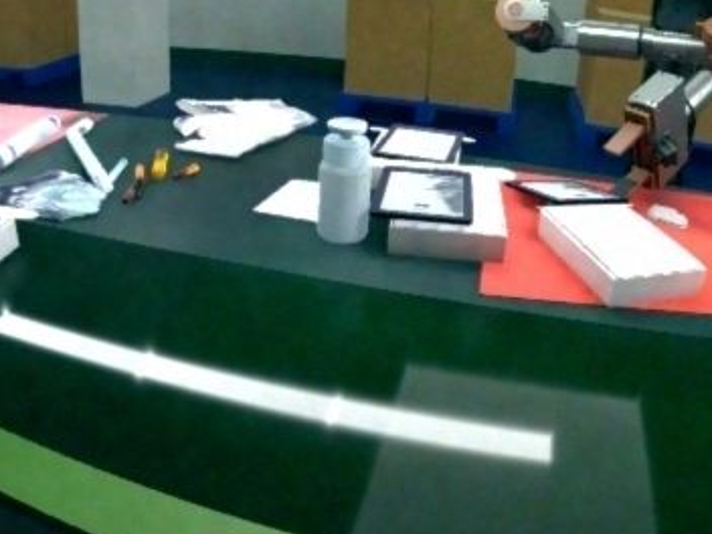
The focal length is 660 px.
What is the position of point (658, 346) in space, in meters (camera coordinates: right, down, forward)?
(0.285, 0.079, 0.577)

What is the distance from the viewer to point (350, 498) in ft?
1.353

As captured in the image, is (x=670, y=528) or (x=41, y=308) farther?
(x=41, y=308)

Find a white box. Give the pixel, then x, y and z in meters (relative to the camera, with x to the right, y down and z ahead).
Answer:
[607, 257], at (0.261, -0.006, 0.650)

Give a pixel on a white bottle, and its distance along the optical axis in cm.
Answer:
[340, 162], 69.0 cm

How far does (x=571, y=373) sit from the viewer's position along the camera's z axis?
541mm

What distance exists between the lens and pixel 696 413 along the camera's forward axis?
49.0cm

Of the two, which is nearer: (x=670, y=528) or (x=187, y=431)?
(x=670, y=528)

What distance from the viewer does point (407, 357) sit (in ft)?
1.821

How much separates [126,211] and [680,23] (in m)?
1.177

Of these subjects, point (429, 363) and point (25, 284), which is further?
point (25, 284)

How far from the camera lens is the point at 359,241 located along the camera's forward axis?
74.4 centimetres

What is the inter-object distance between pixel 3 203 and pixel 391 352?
1.755 ft

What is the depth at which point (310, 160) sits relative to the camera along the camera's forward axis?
97.6 cm

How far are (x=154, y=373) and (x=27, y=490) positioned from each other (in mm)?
156

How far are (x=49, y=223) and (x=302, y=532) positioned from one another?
0.532m

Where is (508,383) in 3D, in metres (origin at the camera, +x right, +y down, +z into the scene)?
(0.125, 0.096, 0.528)

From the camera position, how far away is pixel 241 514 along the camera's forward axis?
1.290 ft

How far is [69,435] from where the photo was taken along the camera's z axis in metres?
0.437
